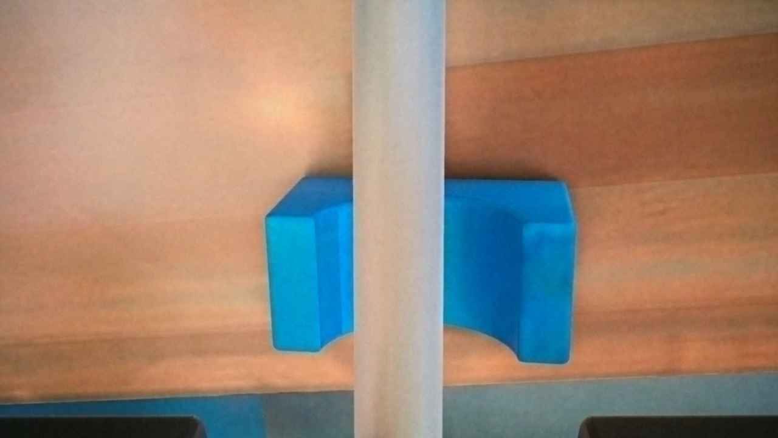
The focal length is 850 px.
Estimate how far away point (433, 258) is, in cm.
13.6
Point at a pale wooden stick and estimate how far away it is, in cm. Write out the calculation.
Position in the image: (403, 271)
Edges: (353, 219), (443, 219)
Span in pixels = 443 - 353 = 90 px
Physical span ~ 1.5 cm
Distance from the camera = focal length * physical span / span in pixels = 850 * 1.5 / 90 = 14.2 cm
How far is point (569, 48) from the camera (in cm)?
18.4
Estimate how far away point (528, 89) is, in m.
0.188
